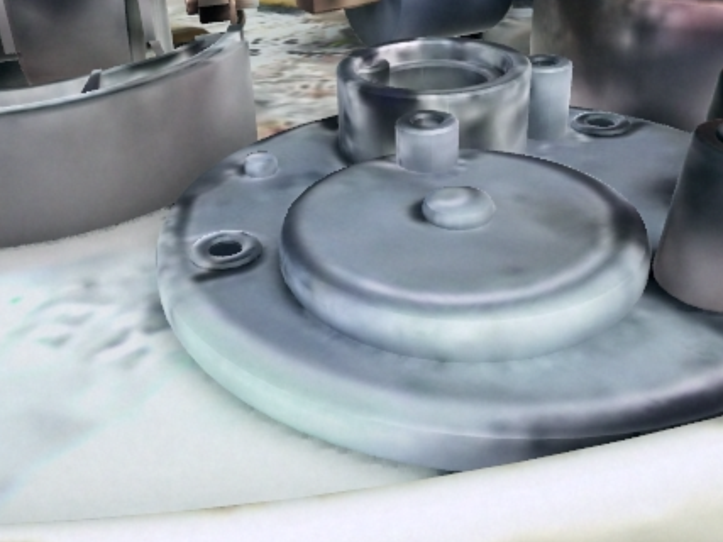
Q1. Check if the point at (442, 454) is closer to camera than the point at (400, 488).
Options: Yes | No
A1. No

Q2. distance from camera to the grey brake shoe at pixel (183, 100)?
Options: 35.7 cm | 16.7 cm | 24.4 cm | 11.4 cm
A2. 16.7 cm

Q3. Give the range difference of the point at (60, 429) relative to the point at (598, 497).
Options: 3.3 cm | 6.2 cm
A3. 3.3 cm

Q4. the camera and the point at (7, 285) more than 8 cm apart?
Options: Yes | No
A4. Yes

